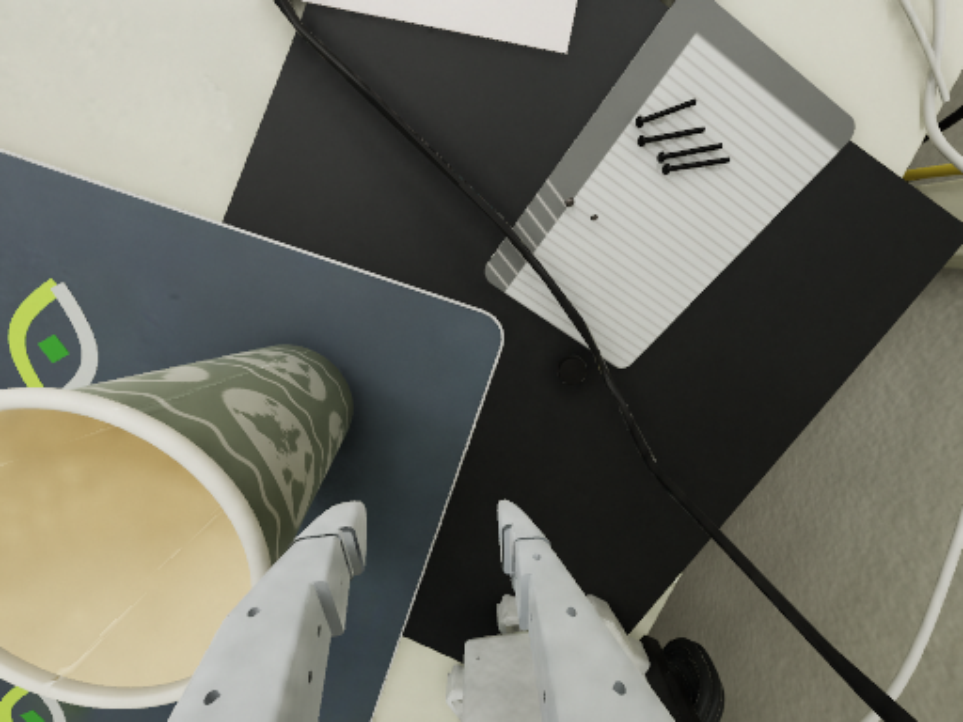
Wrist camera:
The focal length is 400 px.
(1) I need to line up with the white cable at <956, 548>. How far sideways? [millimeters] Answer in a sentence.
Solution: The horizontal offset in the image from the tool tip to the white cable at <956, 548> is 193 millimeters to the right.
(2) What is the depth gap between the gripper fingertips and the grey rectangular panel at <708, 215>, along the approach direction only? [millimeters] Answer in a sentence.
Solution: To be level with the grey rectangular panel at <708, 215>, the gripper must still advance 110 millimeters.
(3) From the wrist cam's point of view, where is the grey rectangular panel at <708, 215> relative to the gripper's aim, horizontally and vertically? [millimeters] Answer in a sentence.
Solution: The in-plane displacement between the gripper axis and the grey rectangular panel at <708, 215> amounts to 110 millimeters to the right and 41 millimeters up.
